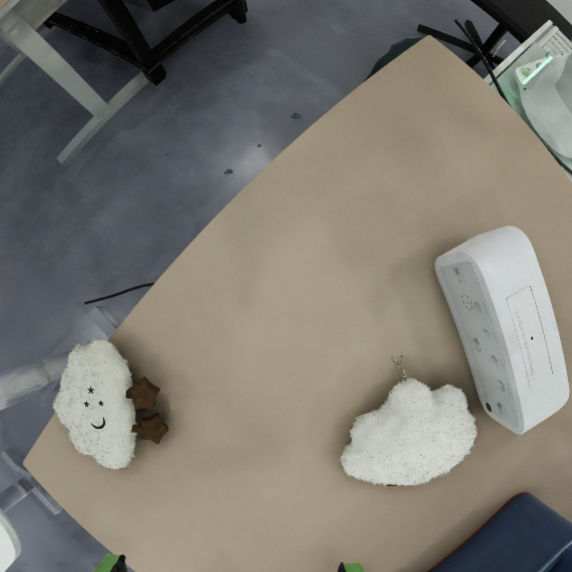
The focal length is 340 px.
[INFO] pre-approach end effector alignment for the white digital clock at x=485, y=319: 15.3 cm right; 11.5 cm up
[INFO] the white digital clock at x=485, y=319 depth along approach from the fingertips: 4.4 cm
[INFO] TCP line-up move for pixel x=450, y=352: 16.0 cm right; 9.7 cm up
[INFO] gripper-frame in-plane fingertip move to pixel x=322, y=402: 5.9 cm right; 6.3 cm up
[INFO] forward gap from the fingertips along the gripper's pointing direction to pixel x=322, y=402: 11.4 cm
